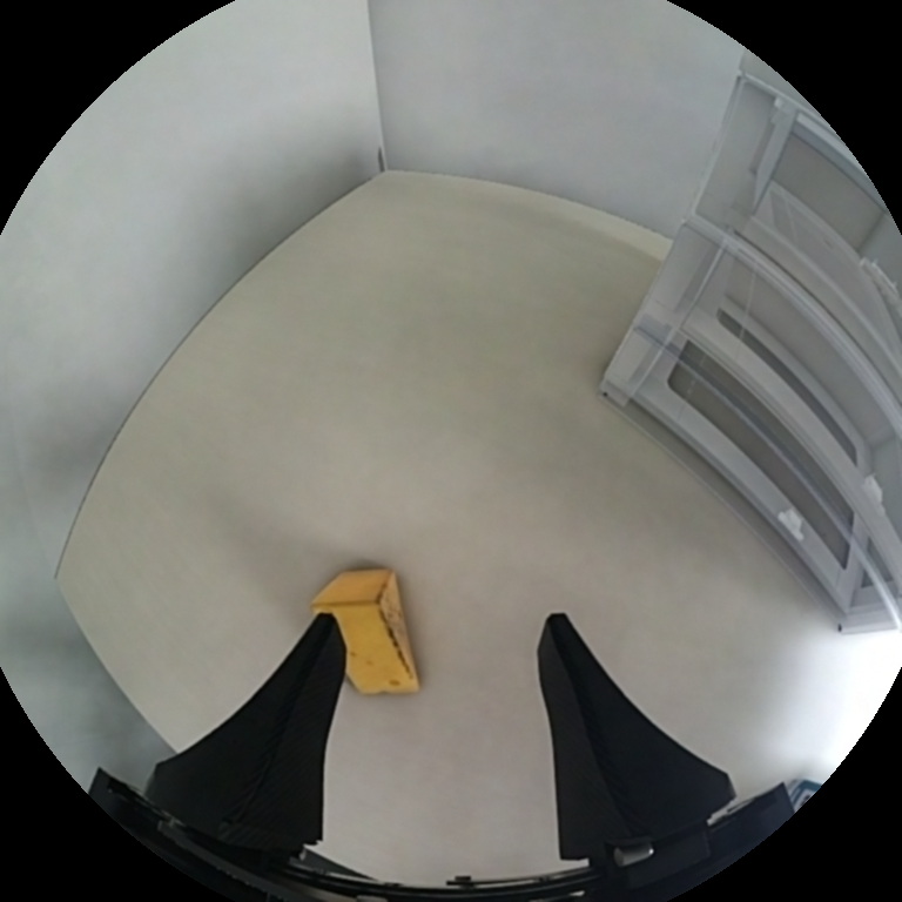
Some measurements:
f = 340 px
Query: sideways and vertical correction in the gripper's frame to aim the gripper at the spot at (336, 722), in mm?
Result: left 62 mm / down 111 mm
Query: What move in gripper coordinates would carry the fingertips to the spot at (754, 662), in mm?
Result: right 218 mm / down 106 mm / forward 6 mm
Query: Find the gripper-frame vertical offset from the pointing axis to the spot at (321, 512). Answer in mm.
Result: down 26 mm
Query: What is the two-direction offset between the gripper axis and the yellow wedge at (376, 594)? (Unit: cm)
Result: left 3.0 cm / down 2.7 cm
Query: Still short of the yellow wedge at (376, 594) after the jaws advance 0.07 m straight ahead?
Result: no
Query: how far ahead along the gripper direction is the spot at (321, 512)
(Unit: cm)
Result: 10.3 cm
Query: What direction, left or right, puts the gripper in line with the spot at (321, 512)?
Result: left
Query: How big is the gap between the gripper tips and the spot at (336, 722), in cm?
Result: 12.8 cm
